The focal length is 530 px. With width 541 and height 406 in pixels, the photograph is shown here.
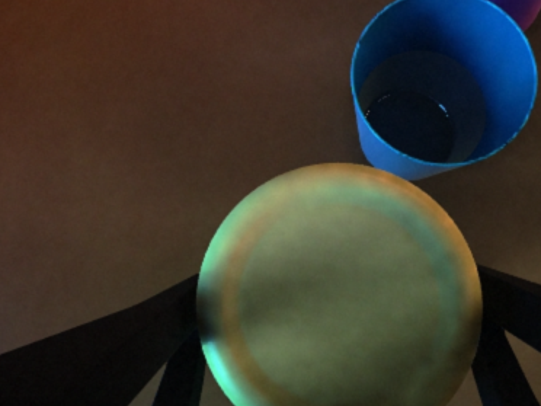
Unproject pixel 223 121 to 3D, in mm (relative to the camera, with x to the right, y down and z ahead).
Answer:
(-27, -48, 313)

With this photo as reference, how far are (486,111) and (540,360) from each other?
139 millimetres

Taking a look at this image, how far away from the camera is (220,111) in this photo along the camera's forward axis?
1.030 ft

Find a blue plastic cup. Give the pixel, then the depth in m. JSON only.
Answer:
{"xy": [429, 69], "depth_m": 0.267}

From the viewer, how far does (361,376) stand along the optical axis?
0.10 metres

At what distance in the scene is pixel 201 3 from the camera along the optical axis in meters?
0.33

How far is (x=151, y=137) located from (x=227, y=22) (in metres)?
0.08

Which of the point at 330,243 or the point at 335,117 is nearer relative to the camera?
the point at 330,243

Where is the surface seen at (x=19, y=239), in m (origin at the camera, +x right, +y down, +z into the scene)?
(-0.144, 0.021, 0.310)

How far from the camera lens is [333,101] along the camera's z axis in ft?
1.02

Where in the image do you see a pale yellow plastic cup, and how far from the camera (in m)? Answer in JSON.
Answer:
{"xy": [352, 319], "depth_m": 0.097}

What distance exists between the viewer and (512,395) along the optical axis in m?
0.10

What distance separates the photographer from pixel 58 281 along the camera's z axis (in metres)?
0.30

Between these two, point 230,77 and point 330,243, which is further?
point 230,77

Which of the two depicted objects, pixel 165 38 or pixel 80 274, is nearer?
pixel 80 274

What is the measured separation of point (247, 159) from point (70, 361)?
0.802 ft

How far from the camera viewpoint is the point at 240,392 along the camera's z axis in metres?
0.10

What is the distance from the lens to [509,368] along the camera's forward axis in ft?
0.36

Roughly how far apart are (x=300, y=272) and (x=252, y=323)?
13 mm
